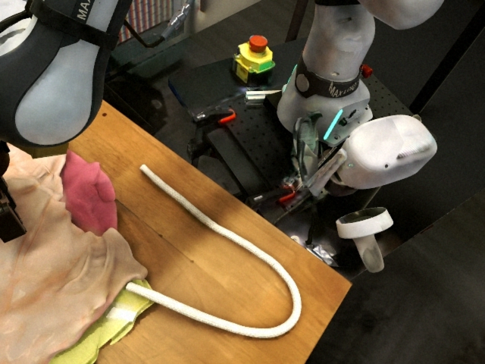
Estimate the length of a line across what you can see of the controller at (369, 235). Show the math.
Actual span ≈ 7.8 cm
Opposite edges: (356, 247), (390, 218)
Apparent span = √((390 − 356)² + (247 − 218)²) = 45 px
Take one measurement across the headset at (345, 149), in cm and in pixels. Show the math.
Actual span ≈ 22.0 cm
Opposite edges: (297, 160), (429, 132)
Apparent span = √((429 − 297)² + (160 − 132)²) = 135 px
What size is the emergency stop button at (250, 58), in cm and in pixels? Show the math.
Actual span ≈ 11.0 cm
Opposite edges: (243, 43), (262, 86)
Apparent span = √((262 − 243)² + (86 − 43)²) = 47 px
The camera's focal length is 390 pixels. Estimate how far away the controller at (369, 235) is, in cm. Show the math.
Depth = focal length × actual span / apparent span = 390 × 7.8 / 45 = 67.6 cm
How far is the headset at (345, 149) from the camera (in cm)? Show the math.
Depth = focal length × actual span / apparent span = 390 × 22.0 / 135 = 63.6 cm
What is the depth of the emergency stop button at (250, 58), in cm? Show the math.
Depth = focal length × actual span / apparent span = 390 × 11.0 / 47 = 91.3 cm
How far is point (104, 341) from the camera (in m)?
0.532
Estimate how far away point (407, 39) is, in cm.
120.2
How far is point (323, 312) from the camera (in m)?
0.612
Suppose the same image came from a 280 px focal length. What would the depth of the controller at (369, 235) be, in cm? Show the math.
Depth = focal length × actual span / apparent span = 280 × 7.8 / 45 = 48.5 cm
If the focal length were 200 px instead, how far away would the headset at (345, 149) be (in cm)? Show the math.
Depth = focal length × actual span / apparent span = 200 × 22.0 / 135 = 32.6 cm
